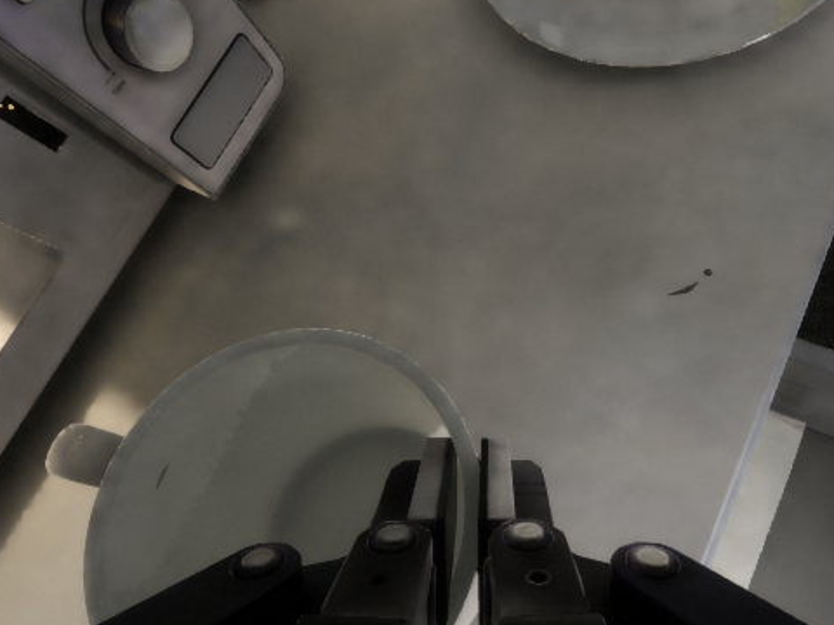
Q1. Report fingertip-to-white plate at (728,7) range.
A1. 24.8 cm

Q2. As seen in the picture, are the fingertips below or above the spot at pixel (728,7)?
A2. below

